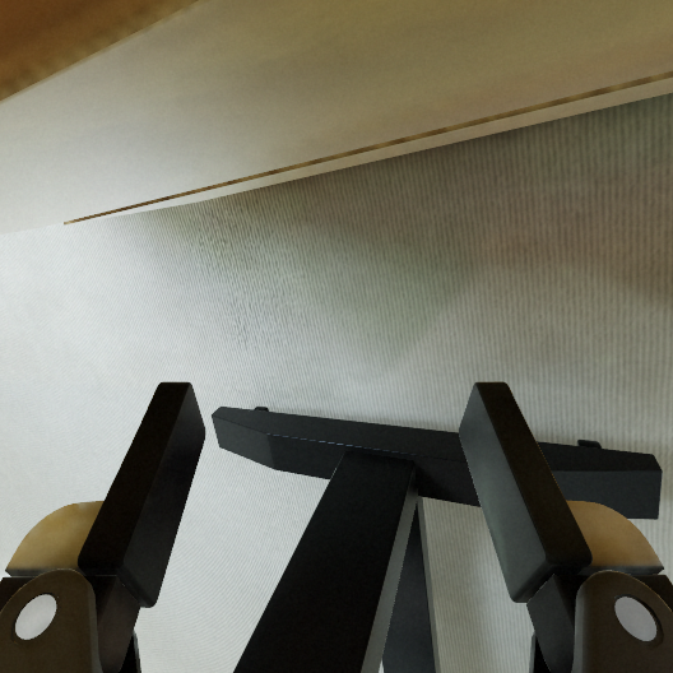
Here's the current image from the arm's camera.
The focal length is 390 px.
Checking: how far is the point at x=460, y=662 from the point at x=671, y=529 (cm)? Round it. Answer: about 50 centimetres
The point at x=671, y=529 or the point at x=417, y=621: which one is farther away from the camera? Answer: the point at x=417, y=621
What's the distance to the point at x=120, y=361 from the camera position (cm)? Round it. Answer: about 84 centimetres
